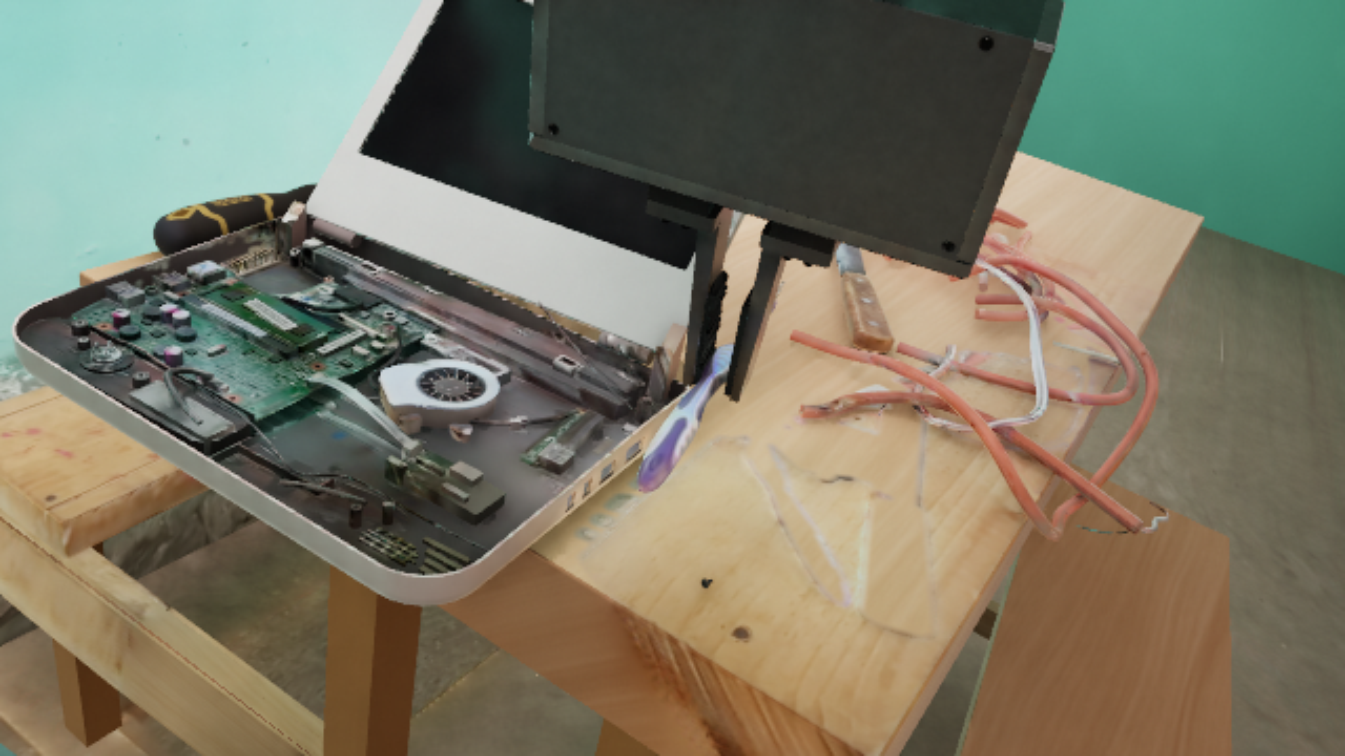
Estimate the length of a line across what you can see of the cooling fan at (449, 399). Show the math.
Real size ≈ 5.6 cm
Edge pixels: (380, 389), (495, 406)
Size in the image = √((495 - 380)² + (406 - 389)²) = 116 px
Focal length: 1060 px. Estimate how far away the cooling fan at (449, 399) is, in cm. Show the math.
Depth = focal length · real size / size in the image = 1060 · 5.6 / 116 = 51.2 cm
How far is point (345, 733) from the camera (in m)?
0.70
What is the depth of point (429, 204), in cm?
61.0
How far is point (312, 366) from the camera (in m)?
0.52
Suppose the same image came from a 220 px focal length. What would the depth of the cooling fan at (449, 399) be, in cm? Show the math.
Depth = focal length · real size / size in the image = 220 · 5.6 / 116 = 10.6 cm
